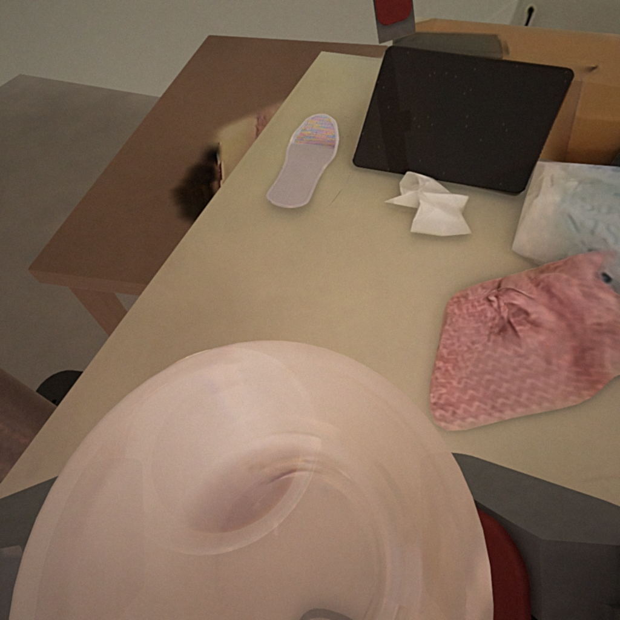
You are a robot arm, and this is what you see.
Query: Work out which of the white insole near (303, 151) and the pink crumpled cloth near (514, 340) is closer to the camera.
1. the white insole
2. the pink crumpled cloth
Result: 2
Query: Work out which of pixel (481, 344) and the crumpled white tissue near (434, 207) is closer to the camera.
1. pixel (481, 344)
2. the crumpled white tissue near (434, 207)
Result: 1
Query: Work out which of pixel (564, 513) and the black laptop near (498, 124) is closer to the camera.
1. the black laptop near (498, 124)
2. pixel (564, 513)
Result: 2
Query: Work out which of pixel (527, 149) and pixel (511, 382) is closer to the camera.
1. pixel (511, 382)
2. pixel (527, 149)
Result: 1
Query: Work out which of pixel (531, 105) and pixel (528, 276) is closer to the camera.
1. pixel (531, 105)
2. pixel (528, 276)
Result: 2
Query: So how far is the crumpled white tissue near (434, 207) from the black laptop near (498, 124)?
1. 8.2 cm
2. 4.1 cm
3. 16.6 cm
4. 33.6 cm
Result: 3
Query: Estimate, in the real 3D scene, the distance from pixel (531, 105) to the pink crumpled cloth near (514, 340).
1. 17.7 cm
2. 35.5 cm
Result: 2
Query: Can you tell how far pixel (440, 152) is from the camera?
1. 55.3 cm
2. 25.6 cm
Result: 1
